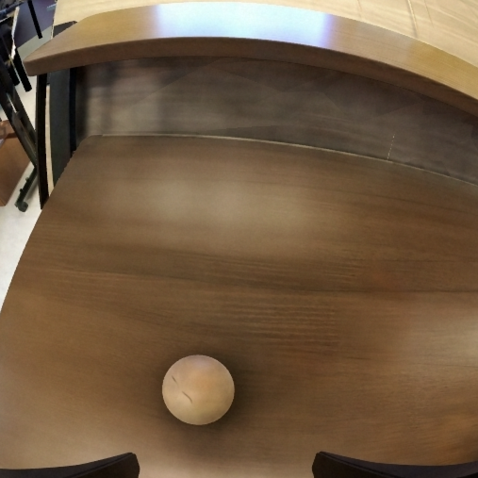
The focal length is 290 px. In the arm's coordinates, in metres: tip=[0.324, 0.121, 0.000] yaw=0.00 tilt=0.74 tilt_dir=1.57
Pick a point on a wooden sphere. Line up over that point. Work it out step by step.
Wooden sphere: at (184, 391)
Spot straight below the gripper: (225, 444)
Error right in the image ≈ -0.021 m
Error up in the image ≈ 0.032 m
Image right, in the arm's axes = (cos(yaw), sin(yaw)) = (cos(0.00), sin(0.00)) = (1.000, 0.000)
Image up, in the arm's axes = (-sin(yaw), cos(yaw)) = (0.000, 1.000)
Move = error right * image right + error up * image up = -0.021 * (1.000, 0.000) + 0.032 * (0.000, 1.000) = (-0.021, 0.032) m
Goal = tip + move = (0.324, 0.121) + (-0.021, 0.032) = (0.303, 0.153) m
Length of the move = sqrt((-0.021)^2 + 0.032^2) = 0.038 m
Lined up already (within 0.02 m)? 0.038 >= 0.02, so no
